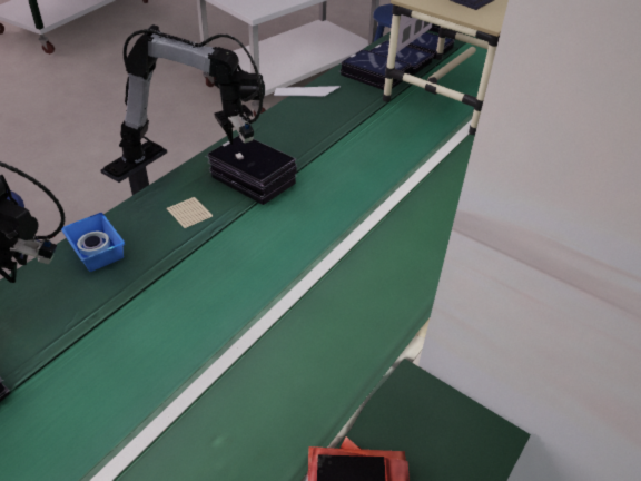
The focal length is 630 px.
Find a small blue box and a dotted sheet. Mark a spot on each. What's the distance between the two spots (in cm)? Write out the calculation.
Small blue box: pixel (78, 227), depth: about 180.0 cm
Dotted sheet: pixel (184, 212), depth: about 191.6 cm
Difference in the image plane: about 27.8 cm
Depth difference = 191.6 - 180.0 = 11.6 cm
Straight-line distance = sqrt(difference in the image plane^2 + depth difference^2) = sqrt(27.8^2 + 11.6^2) = 30.1 cm
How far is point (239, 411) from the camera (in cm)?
142.4
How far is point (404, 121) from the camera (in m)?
2.346
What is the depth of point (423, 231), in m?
1.904
